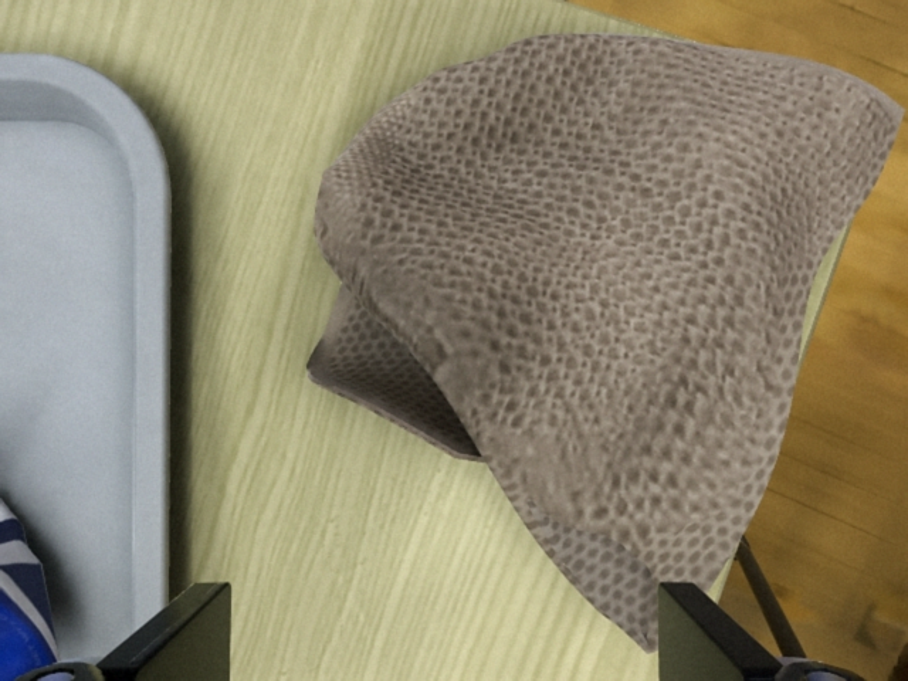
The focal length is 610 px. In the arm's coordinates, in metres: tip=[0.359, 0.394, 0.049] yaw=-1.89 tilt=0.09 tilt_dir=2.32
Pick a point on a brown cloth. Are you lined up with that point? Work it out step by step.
Brown cloth: at (632, 285)
Spot straight below the gripper: (460, 485)
Offset right in the image ≈ 0.053 m
Offset up in the image ≈ 0.072 m
Image right, in the arm's axes = (cos(yaw), sin(yaw)) = (cos(-1.89), sin(-1.89)) = (-0.314, -0.949)
Image up, in the arm's axes = (-sin(yaw), cos(yaw)) = (0.949, -0.314)
Move = offset right · image right + offset up · image up = 0.053 · (-0.314, -0.949) + 0.072 · (0.949, -0.314) = (0.052, -0.073) m
Target = tip + move = (0.359, 0.394) + (0.052, -0.073) = (0.411, 0.321) m
Distance to move = √(0.052² + (-0.073)²) = 0.090 m
Lined up (within 0.02 m)? 0.090 ≥ 0.02, so no
